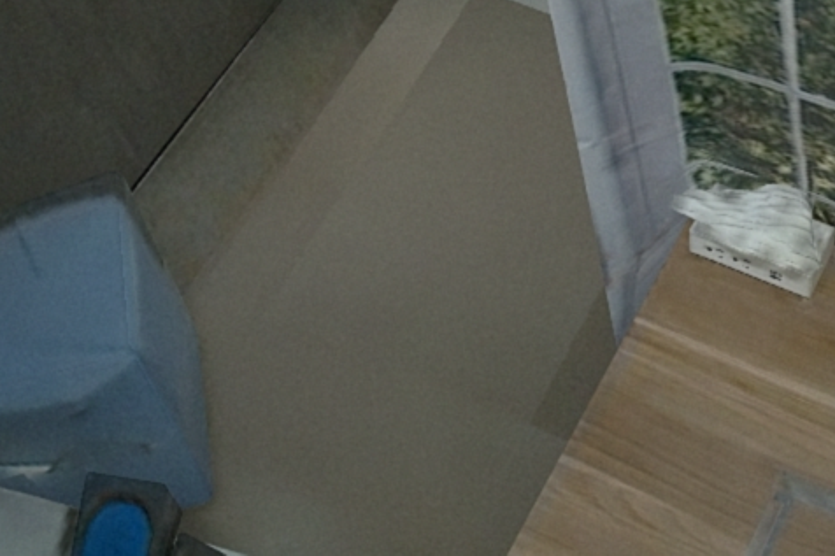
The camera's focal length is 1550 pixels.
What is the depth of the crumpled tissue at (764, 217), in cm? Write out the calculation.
Actual span ≈ 14.6 cm
Edges: (686, 191), (813, 234)
Span in the image = √((813 - 686)² + (234 - 191)²) = 134 px
Depth = focal length · actual span / span in the image = 1550 · 14.6 / 134 = 168.9 cm
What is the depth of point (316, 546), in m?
2.426
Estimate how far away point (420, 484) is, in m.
2.472
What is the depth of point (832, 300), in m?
1.636
